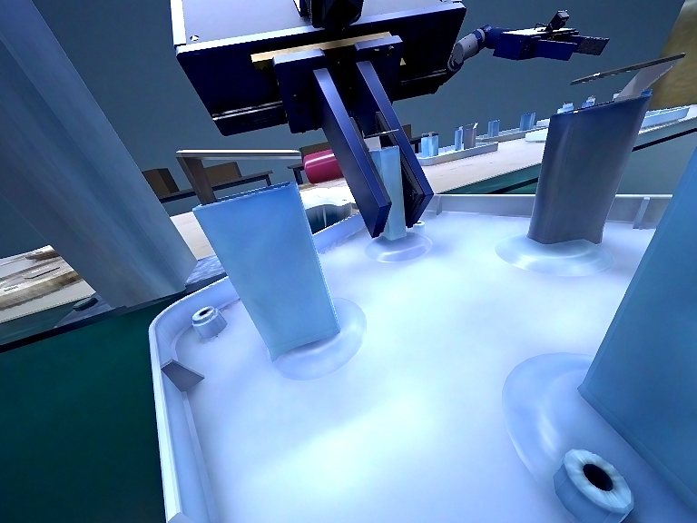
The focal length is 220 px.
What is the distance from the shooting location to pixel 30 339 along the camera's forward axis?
136 mm

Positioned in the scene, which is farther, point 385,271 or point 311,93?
point 311,93

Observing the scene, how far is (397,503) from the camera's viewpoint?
0.032 m

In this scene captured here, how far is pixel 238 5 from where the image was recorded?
0.116 metres

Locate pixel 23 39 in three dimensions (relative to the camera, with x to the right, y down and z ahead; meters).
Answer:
(-0.143, -0.098, 0.096)

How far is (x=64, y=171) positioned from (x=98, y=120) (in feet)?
0.130

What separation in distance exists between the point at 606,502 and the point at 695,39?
2.861 feet

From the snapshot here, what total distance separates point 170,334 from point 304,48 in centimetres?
14.4

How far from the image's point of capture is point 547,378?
0.040 m

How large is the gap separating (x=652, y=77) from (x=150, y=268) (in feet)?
0.739

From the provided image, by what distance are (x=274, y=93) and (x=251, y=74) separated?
1.5cm

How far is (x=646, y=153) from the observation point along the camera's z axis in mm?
236

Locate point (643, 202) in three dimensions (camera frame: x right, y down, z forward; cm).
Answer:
(10.3, -2.1, 7.6)

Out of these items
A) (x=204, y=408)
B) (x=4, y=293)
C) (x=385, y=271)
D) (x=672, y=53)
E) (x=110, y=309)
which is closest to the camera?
(x=204, y=408)

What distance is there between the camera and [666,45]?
0.444 meters

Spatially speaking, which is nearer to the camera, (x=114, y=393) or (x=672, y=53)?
(x=114, y=393)

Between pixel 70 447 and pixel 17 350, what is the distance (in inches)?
4.86

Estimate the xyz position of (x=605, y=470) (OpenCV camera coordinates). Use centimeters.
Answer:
(3.1, 2.5, 2.7)

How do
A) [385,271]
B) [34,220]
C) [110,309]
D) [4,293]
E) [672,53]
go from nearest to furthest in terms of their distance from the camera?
[385,271]
[34,220]
[110,309]
[4,293]
[672,53]

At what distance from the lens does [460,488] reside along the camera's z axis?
0.105 ft

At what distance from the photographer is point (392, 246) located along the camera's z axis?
98 millimetres

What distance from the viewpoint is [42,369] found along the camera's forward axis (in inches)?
4.41

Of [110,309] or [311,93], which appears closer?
[311,93]
